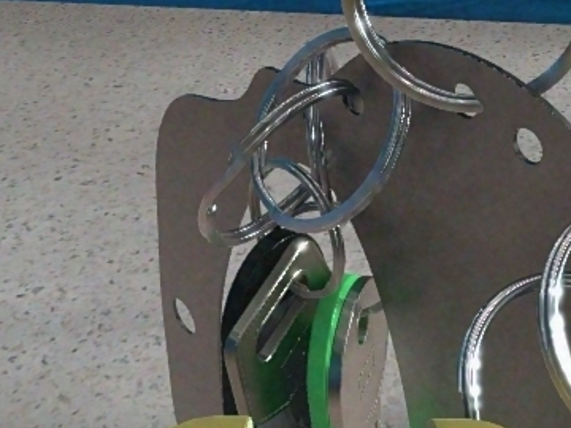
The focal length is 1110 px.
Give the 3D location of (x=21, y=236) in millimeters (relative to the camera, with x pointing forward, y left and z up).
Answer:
(478, 115, -10)

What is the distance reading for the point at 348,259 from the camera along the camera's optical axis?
443 mm

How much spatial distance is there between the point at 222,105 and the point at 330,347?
0.037 metres

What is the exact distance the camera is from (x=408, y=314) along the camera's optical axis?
139 millimetres

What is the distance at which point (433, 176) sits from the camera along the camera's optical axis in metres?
0.123

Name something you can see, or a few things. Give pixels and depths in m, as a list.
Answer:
- metal key plate (467, 275): 0.126 m

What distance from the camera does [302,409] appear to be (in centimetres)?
15.9

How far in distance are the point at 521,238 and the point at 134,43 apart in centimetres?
55.8

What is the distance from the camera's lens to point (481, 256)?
0.122 meters

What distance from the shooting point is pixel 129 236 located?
1.545 ft

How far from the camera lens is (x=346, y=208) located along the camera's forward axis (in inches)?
4.78

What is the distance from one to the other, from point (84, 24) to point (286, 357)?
565 millimetres

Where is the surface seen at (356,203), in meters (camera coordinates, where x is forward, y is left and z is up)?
(0.121, -0.008, 0.001)

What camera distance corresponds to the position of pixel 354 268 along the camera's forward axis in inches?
17.21

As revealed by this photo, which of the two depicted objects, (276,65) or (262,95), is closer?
(262,95)

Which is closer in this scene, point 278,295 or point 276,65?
point 278,295

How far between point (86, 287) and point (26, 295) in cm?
2.4
